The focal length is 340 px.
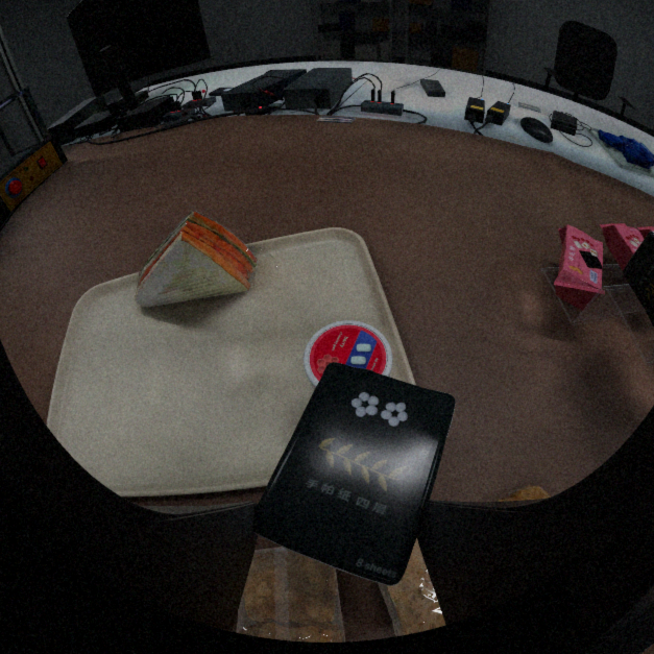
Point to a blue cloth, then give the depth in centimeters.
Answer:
(628, 149), 52.8 centimeters

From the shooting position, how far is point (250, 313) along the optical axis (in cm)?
33.2

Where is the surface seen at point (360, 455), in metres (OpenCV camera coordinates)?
(0.012, 0.045, 0.111)

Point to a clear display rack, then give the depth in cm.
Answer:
[619, 295], 20.3 cm

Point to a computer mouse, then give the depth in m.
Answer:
(542,128), 0.557 m

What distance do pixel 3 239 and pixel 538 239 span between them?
1.12 meters

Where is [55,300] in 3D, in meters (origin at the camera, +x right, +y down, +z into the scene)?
(-0.403, -0.039, 0.383)

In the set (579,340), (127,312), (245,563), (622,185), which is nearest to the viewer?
(245,563)

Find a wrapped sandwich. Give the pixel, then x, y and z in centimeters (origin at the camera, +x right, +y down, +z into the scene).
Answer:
(193, 268), at (-12.5, -5.5, 29.3)

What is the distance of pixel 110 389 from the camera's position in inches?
11.54

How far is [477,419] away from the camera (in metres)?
0.26

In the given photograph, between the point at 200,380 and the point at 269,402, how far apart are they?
72 millimetres

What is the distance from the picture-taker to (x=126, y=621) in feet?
0.04

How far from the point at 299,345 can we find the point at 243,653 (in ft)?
0.97

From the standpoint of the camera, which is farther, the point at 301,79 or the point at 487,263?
the point at 301,79

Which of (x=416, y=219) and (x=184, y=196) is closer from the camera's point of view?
(x=416, y=219)

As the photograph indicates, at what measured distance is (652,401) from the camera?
233 millimetres

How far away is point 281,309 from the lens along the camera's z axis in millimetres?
332

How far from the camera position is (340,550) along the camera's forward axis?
91mm

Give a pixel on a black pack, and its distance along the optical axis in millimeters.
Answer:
(345, 460), 110 millimeters

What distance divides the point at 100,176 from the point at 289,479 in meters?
0.83

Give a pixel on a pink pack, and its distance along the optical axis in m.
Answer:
(585, 255), 0.265 m

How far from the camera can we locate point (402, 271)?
13.84 inches
